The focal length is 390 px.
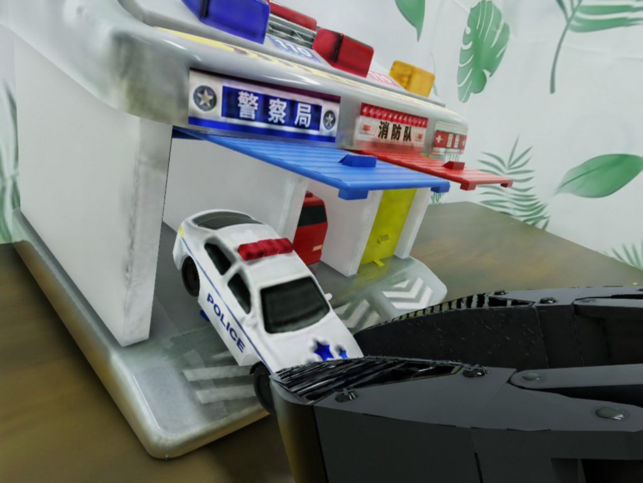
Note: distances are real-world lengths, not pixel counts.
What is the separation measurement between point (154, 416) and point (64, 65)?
0.123 metres

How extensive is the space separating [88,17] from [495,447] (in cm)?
14.6

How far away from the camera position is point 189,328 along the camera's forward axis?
16.9 cm

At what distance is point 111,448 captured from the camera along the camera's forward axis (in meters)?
0.134

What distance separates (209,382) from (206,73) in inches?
4.34

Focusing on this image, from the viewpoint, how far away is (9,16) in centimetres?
16.4

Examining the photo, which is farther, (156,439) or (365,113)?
(365,113)

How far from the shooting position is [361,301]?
235 mm

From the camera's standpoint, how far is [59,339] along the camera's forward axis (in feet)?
0.563

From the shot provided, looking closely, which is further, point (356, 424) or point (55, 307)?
point (55, 307)

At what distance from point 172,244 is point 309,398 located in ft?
0.588

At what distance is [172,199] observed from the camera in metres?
0.248

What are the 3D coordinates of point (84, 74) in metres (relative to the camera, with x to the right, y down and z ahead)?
(-0.074, -0.052, 0.123)

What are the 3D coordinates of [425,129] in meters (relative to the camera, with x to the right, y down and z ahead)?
(0.054, -0.058, 0.202)

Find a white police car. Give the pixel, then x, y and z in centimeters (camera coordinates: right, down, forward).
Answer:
[232, 290], at (-3.2, 1.8, 14.2)

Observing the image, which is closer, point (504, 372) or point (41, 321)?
point (504, 372)

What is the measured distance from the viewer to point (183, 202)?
0.239 m

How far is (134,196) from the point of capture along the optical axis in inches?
4.97
